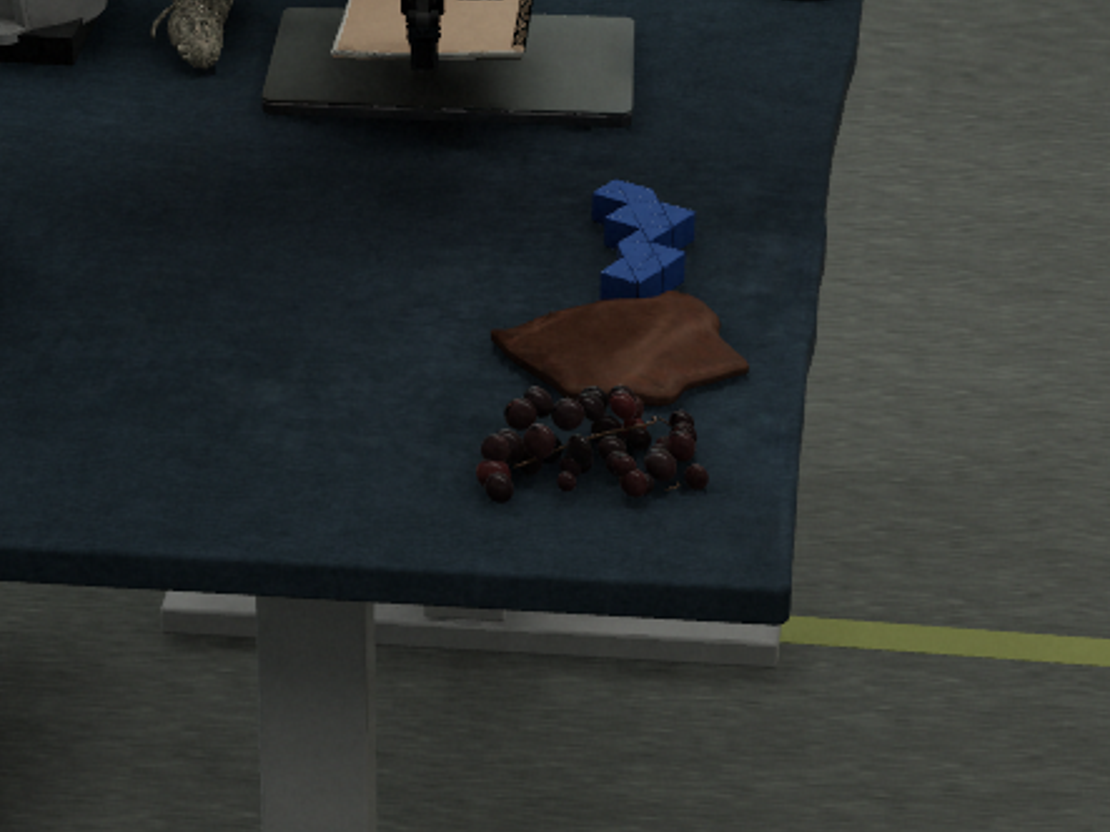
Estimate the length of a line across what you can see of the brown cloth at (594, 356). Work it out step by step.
Physical size ≈ 15.0 cm
Endpoints: (521, 365), (723, 341)
Apparent size = √((723 - 521)² + (365 - 341)²) = 203 px
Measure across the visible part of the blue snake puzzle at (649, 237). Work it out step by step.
Physical size ≈ 6.9 cm
Endpoints: (603, 241), (694, 235)
Apparent size = √((694 - 603)² + (241 - 235)²) = 91 px
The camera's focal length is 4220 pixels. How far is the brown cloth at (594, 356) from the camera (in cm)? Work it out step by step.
Distance from the camera = focal length × physical size / apparent size = 4220 × 15.0 / 203 = 311.8 cm
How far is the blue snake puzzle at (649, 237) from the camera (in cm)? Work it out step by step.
Distance from the camera = focal length × physical size / apparent size = 4220 × 6.9 / 91 = 320.0 cm
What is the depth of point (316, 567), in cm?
278.4
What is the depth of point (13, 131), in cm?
340.6
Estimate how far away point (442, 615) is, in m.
4.13
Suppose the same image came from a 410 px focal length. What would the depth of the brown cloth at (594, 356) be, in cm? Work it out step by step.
Distance from the camera = focal length × physical size / apparent size = 410 × 15.0 / 203 = 30.3 cm
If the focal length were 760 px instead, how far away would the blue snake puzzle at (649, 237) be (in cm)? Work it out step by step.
Distance from the camera = focal length × physical size / apparent size = 760 × 6.9 / 91 = 57.6 cm
